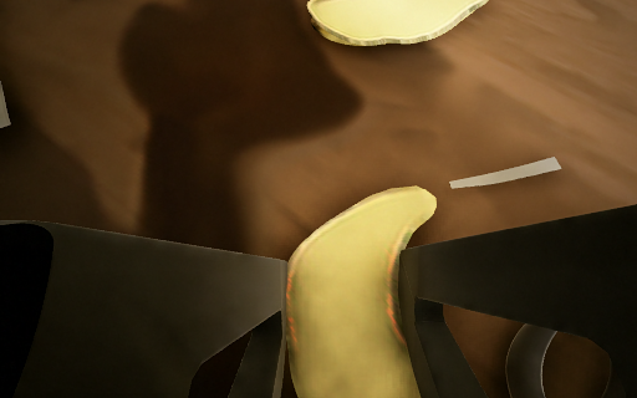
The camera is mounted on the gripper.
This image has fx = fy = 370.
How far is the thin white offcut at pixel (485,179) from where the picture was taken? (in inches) Roughly 4 in.
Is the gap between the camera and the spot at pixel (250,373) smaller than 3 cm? nope
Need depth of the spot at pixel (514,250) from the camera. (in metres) The spot at pixel (514,250) sits about 0.04 m away.
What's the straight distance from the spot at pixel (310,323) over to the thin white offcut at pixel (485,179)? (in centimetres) I'd say 7 cm.
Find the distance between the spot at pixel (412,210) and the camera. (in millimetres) It's 90 mm away.
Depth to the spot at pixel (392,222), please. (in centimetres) That's 9 cm.
